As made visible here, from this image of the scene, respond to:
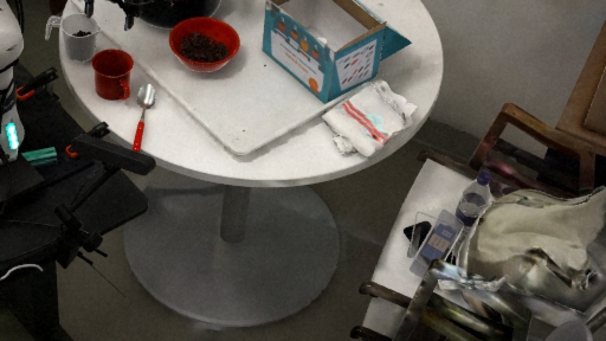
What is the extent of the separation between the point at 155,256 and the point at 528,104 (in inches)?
44.57

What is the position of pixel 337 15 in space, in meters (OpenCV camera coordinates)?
(0.081, -0.359, 3.163)

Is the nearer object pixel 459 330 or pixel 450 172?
pixel 459 330

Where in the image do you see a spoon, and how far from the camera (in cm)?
[148, 95], 304.4 cm

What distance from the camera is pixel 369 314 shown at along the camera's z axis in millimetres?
3110

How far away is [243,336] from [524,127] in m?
0.97

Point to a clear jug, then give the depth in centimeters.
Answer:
(73, 50), 307.8 centimeters

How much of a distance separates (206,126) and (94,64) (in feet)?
0.94

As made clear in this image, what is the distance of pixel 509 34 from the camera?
371.9cm

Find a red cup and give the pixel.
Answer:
(121, 64)

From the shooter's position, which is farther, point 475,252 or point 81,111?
point 81,111

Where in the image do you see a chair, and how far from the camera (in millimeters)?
(411, 327), 2890 millimeters

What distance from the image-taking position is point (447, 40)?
382.6 centimetres

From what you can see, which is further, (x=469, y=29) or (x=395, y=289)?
(x=469, y=29)

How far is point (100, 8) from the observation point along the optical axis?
127.49 inches

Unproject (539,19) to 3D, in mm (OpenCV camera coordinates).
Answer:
(633, -405, 3643)

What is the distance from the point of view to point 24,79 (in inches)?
119.76

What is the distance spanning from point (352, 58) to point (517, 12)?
79.5 centimetres

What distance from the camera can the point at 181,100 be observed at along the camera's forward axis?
3.02 metres

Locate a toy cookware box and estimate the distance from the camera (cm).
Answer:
(337, 70), 302.9 cm

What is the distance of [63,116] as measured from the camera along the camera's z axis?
2.98 metres

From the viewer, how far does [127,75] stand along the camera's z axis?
9.846 ft

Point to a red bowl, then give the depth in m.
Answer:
(198,24), 3.171 m
